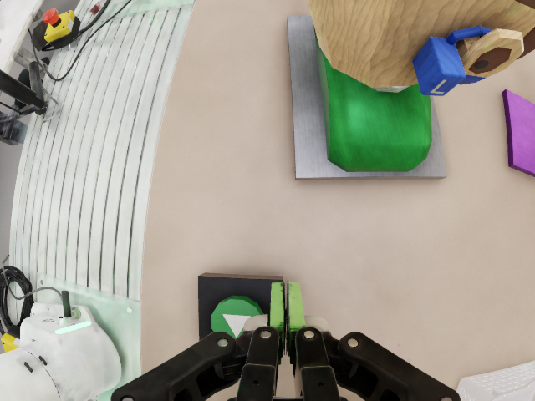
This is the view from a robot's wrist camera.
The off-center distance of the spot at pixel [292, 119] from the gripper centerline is 0.9 cm to the right.
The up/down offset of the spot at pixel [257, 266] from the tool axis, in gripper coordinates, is 4.0 cm down.
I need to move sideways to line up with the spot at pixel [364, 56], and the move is 3.9 cm to the right.
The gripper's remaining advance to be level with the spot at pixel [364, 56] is 1.0 cm.
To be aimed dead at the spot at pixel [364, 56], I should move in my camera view up.
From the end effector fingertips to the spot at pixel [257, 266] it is 10.5 cm.
